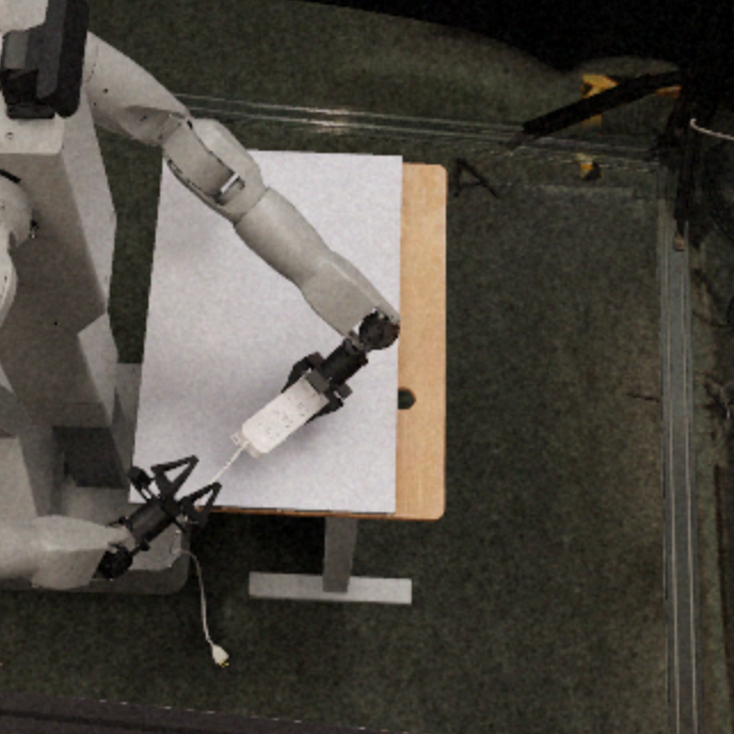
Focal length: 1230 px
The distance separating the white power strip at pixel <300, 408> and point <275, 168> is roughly 61 cm.
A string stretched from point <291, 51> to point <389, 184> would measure 112 cm.
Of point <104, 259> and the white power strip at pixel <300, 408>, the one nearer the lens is point <104, 259>.
